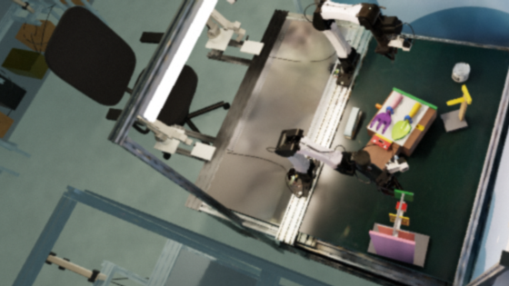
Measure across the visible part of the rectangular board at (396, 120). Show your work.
Actual size ≈ 22.0 cm
Opposite edges: (385, 137), (411, 99)
Size in the image = √((411 − 385)² + (137 − 99)²) = 46 px
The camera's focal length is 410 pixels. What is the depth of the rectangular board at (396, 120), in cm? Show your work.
Depth = focal length × actual size ÷ size in the image = 410 × 22.0 ÷ 46 = 196.1 cm
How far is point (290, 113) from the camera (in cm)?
213.7
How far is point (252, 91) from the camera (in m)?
2.25
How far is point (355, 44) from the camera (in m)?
2.19
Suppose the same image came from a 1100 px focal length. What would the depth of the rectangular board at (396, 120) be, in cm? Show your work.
Depth = focal length × actual size ÷ size in the image = 1100 × 22.0 ÷ 46 = 526.1 cm
